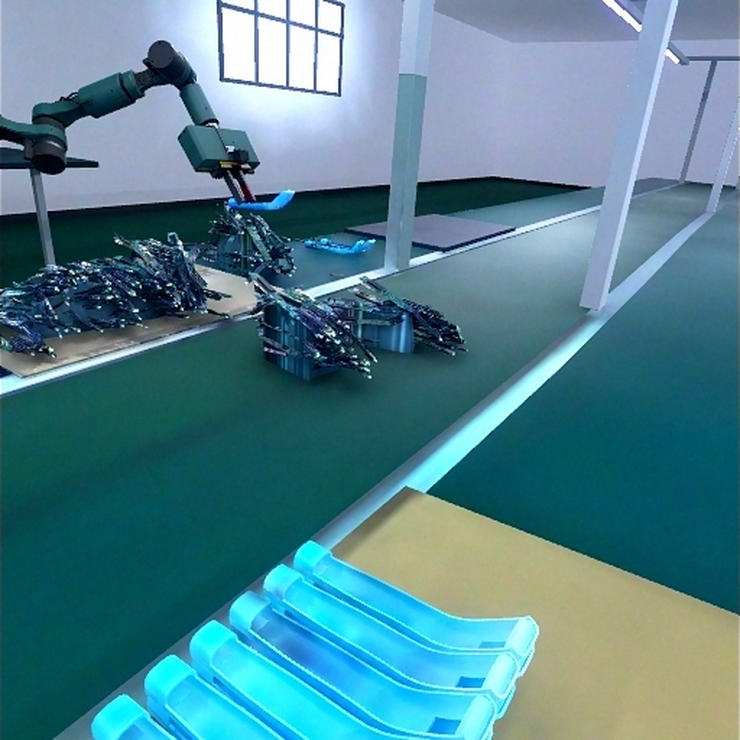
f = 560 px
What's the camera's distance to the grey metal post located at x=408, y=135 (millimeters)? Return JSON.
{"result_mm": 1166}
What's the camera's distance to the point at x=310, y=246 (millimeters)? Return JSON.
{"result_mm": 1444}
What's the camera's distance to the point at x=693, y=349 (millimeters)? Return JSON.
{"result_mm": 925}
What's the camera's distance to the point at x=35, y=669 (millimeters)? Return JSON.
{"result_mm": 333}
